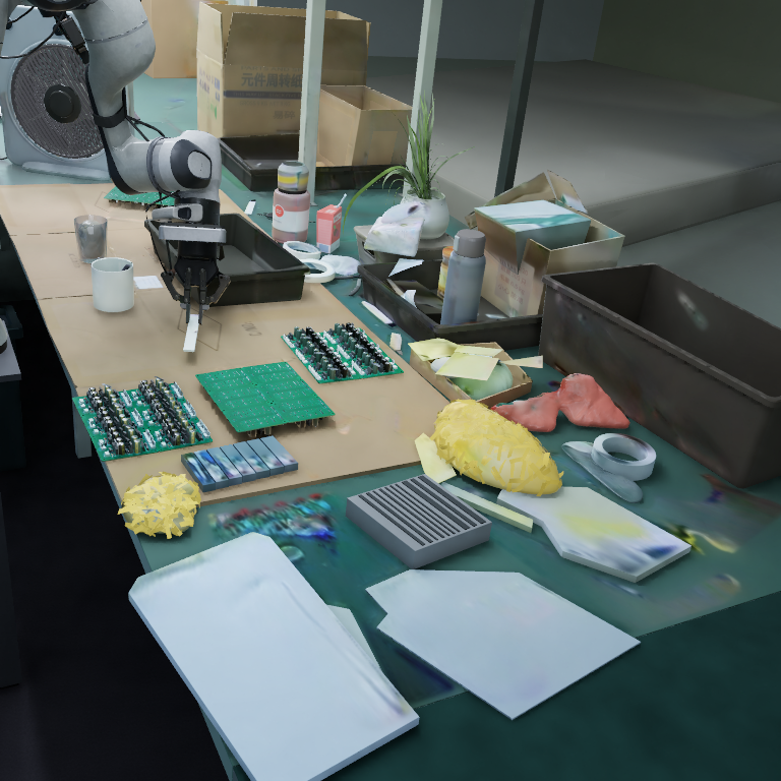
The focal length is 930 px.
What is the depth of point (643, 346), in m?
1.659
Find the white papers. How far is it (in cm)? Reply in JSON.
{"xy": [540, 631], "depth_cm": 118.5}
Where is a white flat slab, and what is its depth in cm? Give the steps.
Location: (603, 523)
Opposite edges: (523, 493), (658, 569)
Span in pixels = sqrt((658 - 523)**2 + (569 - 493)**2) = 155 px
True span ~ 23.4 cm
Depth = focal length * true span / span in pixels = 930 * 23.4 / 155 = 140.4 cm
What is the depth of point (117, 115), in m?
1.679
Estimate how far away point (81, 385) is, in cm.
161.1
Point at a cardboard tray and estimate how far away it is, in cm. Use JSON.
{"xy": [454, 366], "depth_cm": 171.7}
